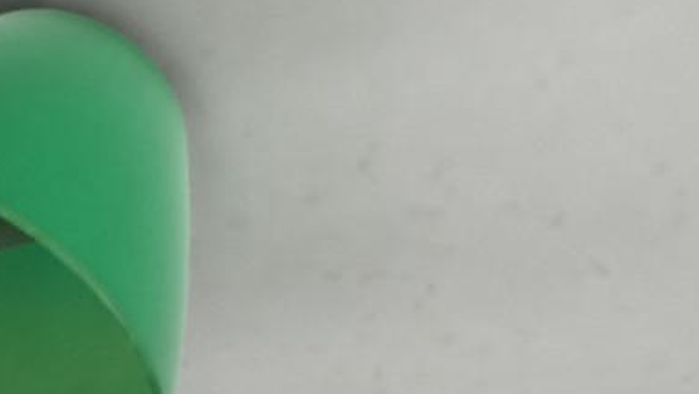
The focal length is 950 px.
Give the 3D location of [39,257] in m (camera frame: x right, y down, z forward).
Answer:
(-0.065, 0.013, 0.193)

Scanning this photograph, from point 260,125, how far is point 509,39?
5.0cm

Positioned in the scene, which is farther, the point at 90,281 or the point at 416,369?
the point at 416,369

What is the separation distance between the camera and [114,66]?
6.16 inches

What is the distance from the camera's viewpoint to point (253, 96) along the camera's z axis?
0.183 meters

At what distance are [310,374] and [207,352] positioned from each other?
0.95 inches

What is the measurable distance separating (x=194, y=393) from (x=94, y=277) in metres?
0.122

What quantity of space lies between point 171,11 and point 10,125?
2.48 inches

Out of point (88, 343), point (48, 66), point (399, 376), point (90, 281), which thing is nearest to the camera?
point (90, 281)

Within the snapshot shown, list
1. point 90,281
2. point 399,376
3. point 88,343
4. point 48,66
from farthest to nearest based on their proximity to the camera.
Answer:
1. point 399,376
2. point 88,343
3. point 48,66
4. point 90,281

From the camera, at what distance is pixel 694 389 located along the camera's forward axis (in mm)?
214

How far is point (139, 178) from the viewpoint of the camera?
134mm

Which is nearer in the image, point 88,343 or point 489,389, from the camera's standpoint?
point 88,343

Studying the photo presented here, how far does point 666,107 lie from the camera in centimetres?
18.0

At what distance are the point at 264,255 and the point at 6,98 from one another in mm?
87

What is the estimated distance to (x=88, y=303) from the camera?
184 millimetres

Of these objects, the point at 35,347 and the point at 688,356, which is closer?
the point at 35,347

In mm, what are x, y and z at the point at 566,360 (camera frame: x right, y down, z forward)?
(47, 36, 212)

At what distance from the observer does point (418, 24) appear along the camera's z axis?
0.173 metres

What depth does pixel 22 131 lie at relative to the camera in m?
0.118

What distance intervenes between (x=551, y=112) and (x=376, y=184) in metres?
0.036

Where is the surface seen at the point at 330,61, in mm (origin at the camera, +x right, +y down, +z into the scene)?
(-4, -25, 178)

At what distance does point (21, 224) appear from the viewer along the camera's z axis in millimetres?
104
